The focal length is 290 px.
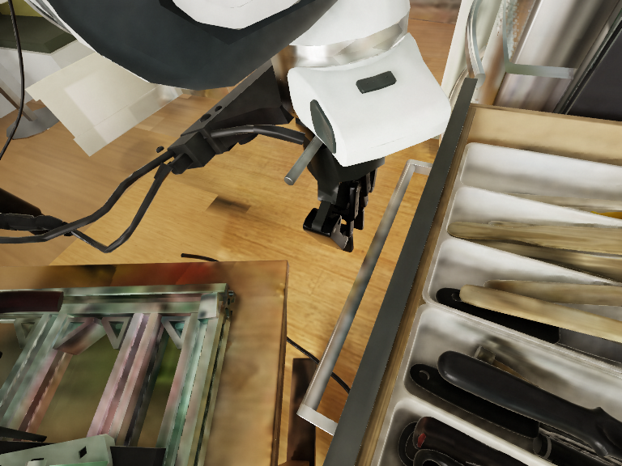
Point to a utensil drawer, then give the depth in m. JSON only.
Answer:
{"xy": [585, 133], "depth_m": 0.393}

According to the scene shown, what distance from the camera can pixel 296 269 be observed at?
1.26 m

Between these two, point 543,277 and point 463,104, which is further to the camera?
point 463,104

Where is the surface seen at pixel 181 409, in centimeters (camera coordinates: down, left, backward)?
(18.5, 13.5, -30.2)

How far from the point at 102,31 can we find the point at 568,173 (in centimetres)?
54.0

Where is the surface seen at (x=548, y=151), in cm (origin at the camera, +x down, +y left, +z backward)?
(-12.2, -35.5, -43.2)

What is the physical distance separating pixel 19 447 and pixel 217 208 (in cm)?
131.9

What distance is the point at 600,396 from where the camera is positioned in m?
0.28

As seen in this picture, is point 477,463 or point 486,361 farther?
point 486,361

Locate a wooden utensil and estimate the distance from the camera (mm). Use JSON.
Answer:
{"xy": [594, 239], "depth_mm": 337}

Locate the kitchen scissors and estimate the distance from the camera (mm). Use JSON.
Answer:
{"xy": [402, 442], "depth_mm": 268}

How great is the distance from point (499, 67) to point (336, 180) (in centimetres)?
44.0

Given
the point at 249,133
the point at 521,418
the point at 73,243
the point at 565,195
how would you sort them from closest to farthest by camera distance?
1. the point at 249,133
2. the point at 521,418
3. the point at 565,195
4. the point at 73,243

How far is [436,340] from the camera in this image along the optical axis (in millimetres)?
328

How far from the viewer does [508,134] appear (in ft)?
1.44

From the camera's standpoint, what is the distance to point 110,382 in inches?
12.45

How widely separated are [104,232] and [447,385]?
5.763 feet

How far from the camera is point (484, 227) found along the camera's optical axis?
38.7cm

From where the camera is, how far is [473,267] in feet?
1.21

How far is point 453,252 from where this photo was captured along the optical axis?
0.36 m

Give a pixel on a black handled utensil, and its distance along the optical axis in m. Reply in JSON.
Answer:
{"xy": [575, 422], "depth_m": 0.224}
